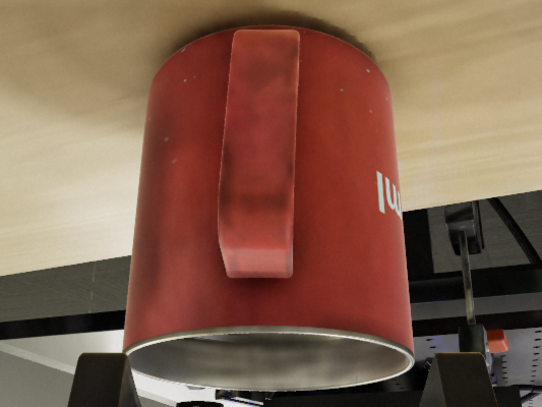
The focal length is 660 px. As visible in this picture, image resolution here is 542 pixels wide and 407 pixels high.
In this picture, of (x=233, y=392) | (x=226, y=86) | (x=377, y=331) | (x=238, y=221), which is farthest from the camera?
(x=233, y=392)

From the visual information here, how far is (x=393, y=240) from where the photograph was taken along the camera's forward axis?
18.4 centimetres

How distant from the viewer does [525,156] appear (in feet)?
0.897

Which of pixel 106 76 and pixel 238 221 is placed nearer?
pixel 238 221

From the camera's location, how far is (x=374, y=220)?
0.180 m

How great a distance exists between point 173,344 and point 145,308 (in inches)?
2.07

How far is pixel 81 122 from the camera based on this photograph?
25.1 cm

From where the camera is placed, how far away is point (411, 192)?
305mm

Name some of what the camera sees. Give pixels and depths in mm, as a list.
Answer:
- red mug (282, 176): 140 mm

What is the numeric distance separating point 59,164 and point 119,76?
7.4 centimetres

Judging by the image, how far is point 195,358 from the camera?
0.741ft

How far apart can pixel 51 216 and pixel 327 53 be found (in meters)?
0.194

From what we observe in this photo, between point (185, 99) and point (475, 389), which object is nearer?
point (475, 389)

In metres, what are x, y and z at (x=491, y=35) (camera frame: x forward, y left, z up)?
(0.204, -0.068, 0.052)

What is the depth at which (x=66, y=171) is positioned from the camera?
28.8 centimetres

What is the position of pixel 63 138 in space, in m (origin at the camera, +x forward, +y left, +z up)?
(0.263, 0.083, 0.026)

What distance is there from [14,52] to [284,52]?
0.342 ft

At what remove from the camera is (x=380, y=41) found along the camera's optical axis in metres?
0.207
